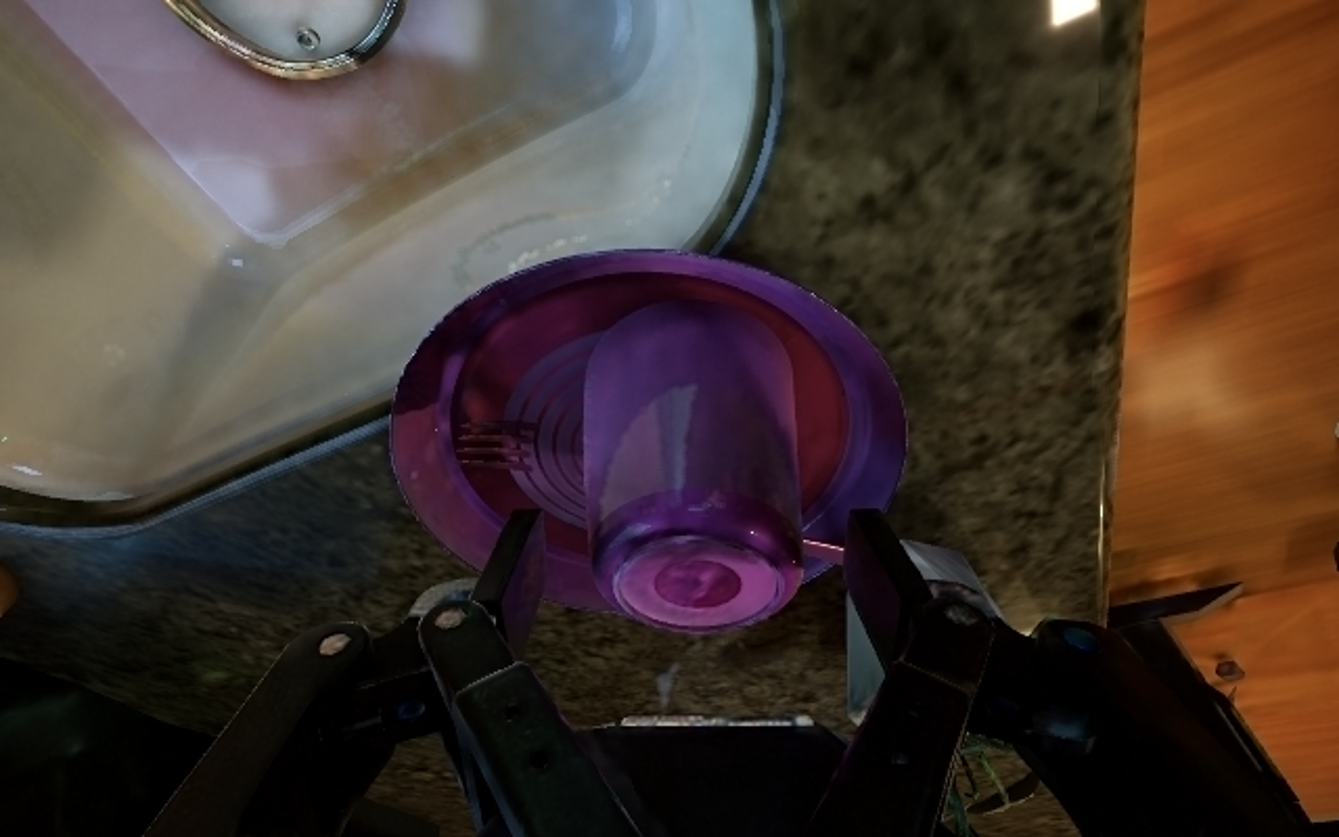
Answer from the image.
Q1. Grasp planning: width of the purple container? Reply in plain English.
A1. Maybe 0.060 metres.

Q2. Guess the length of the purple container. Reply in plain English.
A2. close to 0.101 metres

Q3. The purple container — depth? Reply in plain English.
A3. The depth is 0.143 metres.

